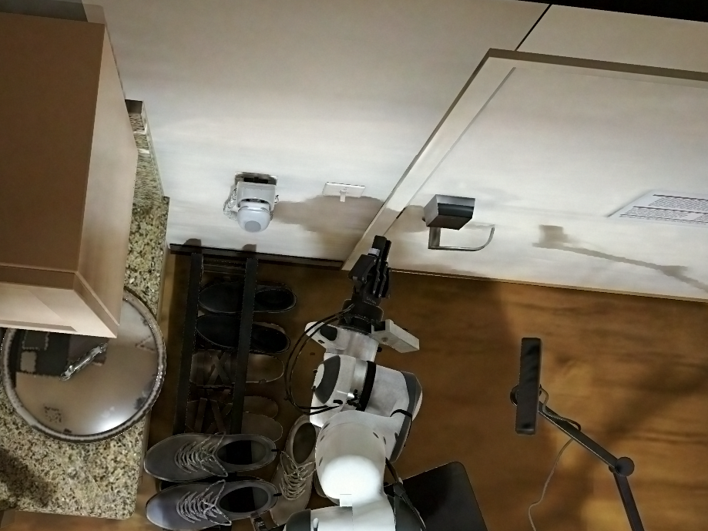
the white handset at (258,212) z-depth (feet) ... 9.1
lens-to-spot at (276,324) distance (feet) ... 13.2
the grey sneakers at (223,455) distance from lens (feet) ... 11.9
